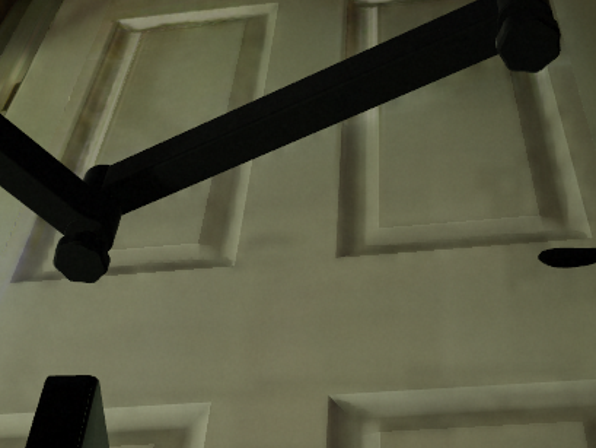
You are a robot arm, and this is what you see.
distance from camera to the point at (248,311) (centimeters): 101.1
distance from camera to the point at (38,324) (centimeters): 104.1
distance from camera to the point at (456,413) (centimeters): 88.0
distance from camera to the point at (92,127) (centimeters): 135.6
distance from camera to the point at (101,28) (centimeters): 156.8
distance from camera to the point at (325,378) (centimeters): 92.4
